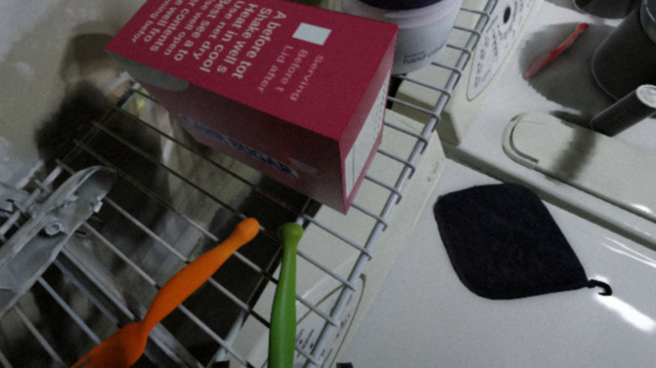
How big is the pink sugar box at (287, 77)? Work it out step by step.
True span ≈ 16.1 cm
Edges: (142, 5), (383, 125)
Span in the image = √((383 - 142)² + (125 - 5)²) = 269 px
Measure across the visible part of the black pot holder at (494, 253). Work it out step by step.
True span ≈ 16.7 cm
Edges: (520, 184), (524, 297)
Span in the image = √((524 - 520)² + (297 - 184)²) = 113 px
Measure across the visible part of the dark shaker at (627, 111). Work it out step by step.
True span ≈ 4.5 cm
Edges: (620, 99), (635, 124)
Span in the image = √((635 - 620)² + (124 - 99)²) = 29 px
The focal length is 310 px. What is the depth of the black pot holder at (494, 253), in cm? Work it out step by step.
Distance from the camera = focal length · true span / span in the image = 310 · 16.7 / 113 = 45.8 cm
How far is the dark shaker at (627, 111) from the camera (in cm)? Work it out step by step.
Distance from the camera = focal length · true span / span in the image = 310 · 4.5 / 29 = 48.1 cm
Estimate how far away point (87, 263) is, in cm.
26.9
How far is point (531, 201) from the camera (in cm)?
48.1
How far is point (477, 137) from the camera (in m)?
0.556
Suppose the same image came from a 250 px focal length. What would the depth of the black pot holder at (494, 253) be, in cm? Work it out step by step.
Distance from the camera = focal length · true span / span in the image = 250 · 16.7 / 113 = 36.9 cm
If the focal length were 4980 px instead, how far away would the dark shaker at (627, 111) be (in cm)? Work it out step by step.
Distance from the camera = focal length · true span / span in the image = 4980 · 4.5 / 29 = 772.8 cm
